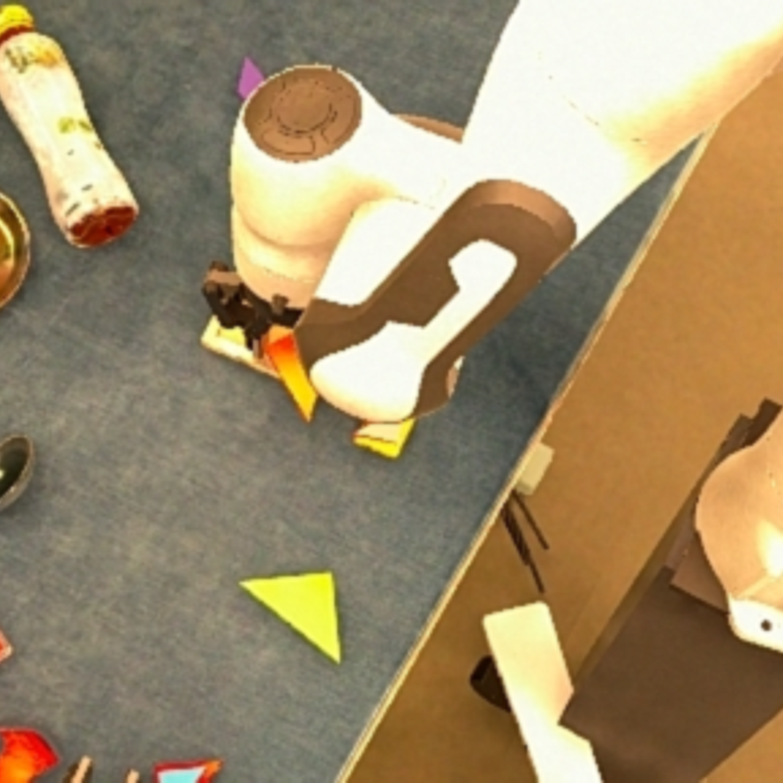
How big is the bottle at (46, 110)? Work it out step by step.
True size ≈ 20.1 cm
Edge pixels: (7, 30), (110, 241)
Size in the image = √((110 − 7)² + (241 − 30)²) = 235 px
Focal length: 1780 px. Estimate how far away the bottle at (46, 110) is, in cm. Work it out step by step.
Depth = focal length × true size ÷ size in the image = 1780 × 20.1 ÷ 235 = 152.2 cm
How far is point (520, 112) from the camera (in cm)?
85.7
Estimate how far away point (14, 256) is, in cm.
144.1
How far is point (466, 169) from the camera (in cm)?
89.2
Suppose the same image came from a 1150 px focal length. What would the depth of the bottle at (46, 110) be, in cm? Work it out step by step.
Depth = focal length × true size ÷ size in the image = 1150 × 20.1 ÷ 235 = 98.4 cm
